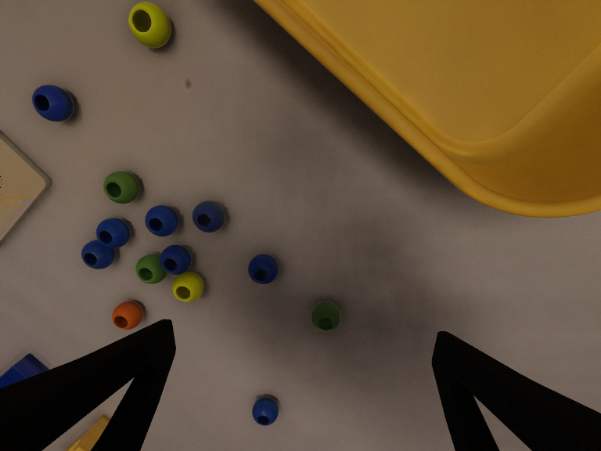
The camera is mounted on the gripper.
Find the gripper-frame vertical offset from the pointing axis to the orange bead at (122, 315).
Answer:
Down 5.4 cm.
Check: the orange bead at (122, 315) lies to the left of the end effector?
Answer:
Yes.
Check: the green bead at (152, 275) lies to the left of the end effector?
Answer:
Yes.
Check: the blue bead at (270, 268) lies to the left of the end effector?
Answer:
Yes.
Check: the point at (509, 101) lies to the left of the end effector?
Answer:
No.
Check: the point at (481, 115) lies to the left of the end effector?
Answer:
No.
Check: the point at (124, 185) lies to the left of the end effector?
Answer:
Yes.
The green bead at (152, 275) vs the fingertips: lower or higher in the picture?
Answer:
Higher.
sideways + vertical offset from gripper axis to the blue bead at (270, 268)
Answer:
Left 2.2 cm, then down 1.6 cm.
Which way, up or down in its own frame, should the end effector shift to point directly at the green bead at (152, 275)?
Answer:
Down.
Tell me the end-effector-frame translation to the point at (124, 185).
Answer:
Left 10.3 cm, then up 3.1 cm, then forward 8.5 cm.
